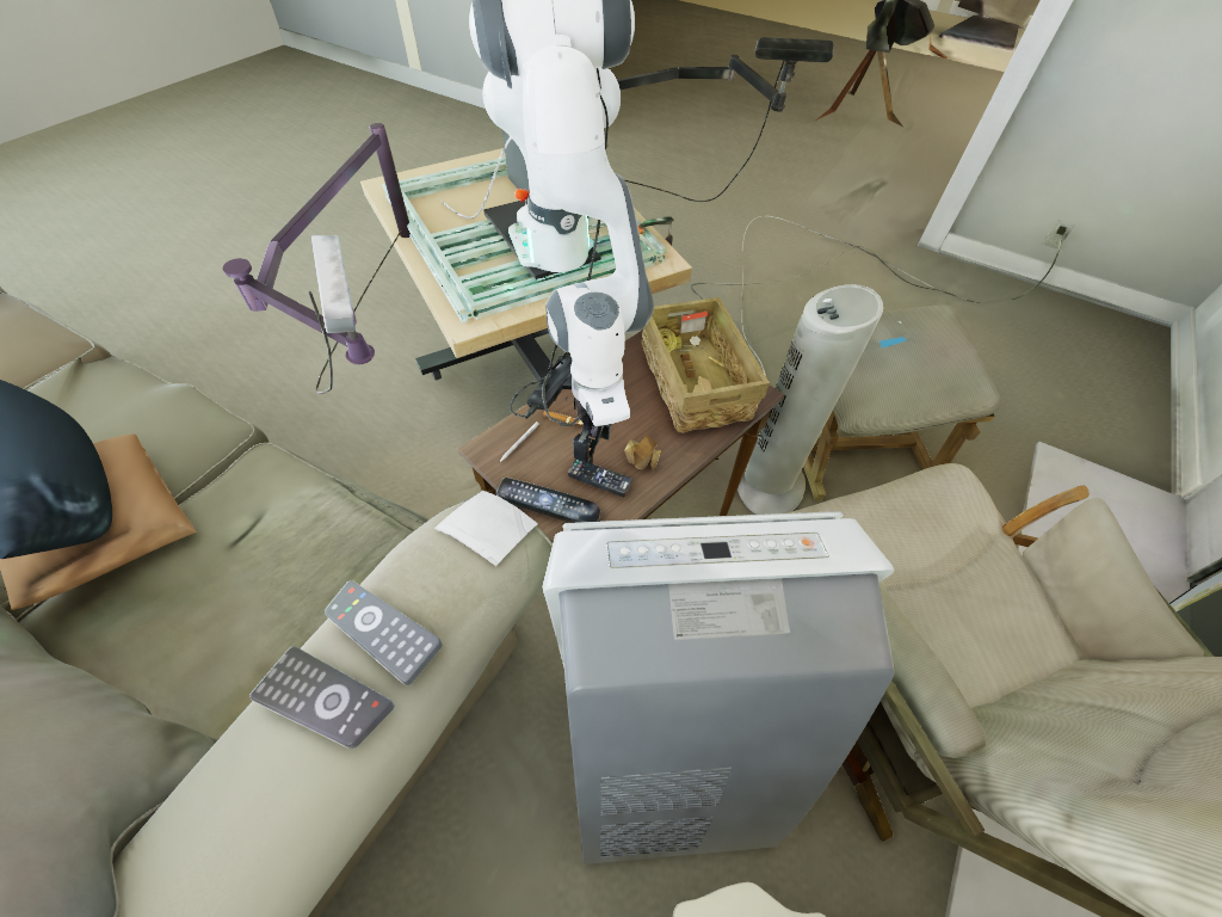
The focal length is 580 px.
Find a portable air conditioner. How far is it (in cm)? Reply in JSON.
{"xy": [730, 641], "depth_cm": 77.8}
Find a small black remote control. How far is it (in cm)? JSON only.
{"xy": [612, 481], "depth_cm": 119.1}
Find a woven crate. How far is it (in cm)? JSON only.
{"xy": [713, 411], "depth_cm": 125.5}
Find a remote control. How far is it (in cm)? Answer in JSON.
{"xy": [296, 684], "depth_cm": 80.4}
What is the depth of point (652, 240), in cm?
142.5
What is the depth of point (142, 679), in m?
1.07
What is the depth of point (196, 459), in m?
1.39
